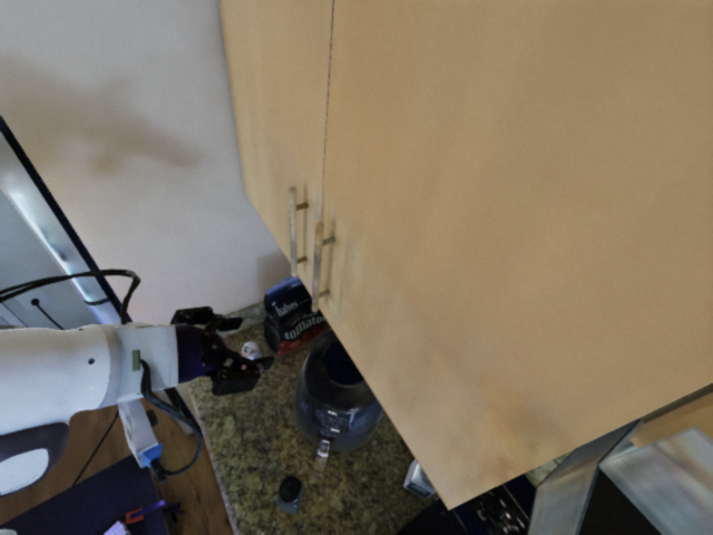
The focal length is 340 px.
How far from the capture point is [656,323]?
0.619 feet

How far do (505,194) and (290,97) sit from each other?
369 mm

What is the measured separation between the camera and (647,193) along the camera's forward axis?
0.568 ft

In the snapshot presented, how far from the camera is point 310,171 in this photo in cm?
51.3

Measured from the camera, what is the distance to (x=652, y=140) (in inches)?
6.49

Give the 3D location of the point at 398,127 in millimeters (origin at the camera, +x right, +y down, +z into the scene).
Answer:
(38, -128, 316)

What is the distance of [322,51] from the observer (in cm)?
38.1

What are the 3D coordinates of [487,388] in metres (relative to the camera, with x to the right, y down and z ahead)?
(0.125, 0.115, 0.329)

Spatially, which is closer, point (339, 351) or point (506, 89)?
point (506, 89)

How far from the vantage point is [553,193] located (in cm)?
21.4

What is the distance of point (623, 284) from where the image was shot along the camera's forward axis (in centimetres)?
19.6

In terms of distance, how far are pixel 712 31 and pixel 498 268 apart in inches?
6.51

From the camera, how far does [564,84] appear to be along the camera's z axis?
0.189 metres

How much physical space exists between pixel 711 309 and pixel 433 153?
0.653 ft

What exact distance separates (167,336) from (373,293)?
0.812ft

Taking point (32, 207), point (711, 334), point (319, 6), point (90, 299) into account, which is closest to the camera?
point (711, 334)

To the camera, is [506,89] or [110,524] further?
[110,524]

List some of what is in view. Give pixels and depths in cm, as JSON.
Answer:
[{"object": "air fryer", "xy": [311, 433], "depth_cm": 96.4}, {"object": "bottle", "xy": [293, 504], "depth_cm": 85.0}]
